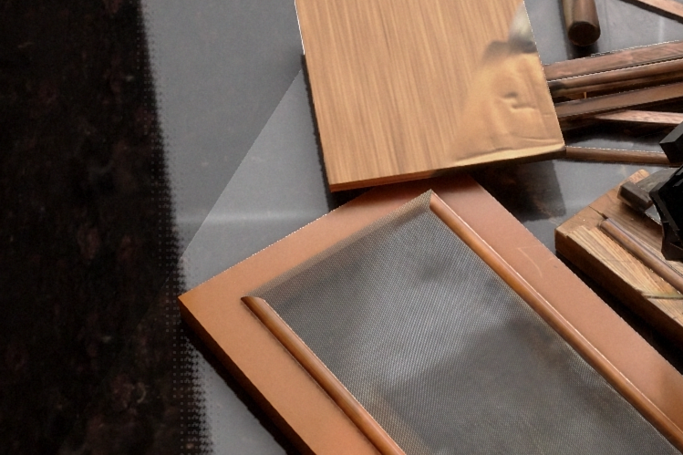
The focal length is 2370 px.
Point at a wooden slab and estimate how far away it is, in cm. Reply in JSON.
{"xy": [468, 38], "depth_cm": 291.1}
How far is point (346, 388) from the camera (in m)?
2.555
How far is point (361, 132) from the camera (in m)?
2.801
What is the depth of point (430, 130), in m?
2.800
